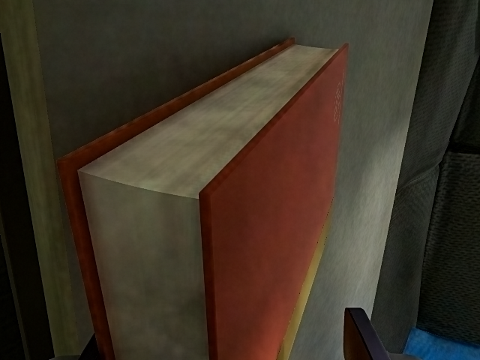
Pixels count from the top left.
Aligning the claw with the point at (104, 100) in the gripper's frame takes 62 mm left and 90 mm up.
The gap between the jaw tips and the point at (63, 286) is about 90 mm.
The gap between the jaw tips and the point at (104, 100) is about 115 mm.
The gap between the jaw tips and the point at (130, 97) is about 116 mm.
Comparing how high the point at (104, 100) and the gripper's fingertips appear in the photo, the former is higher.
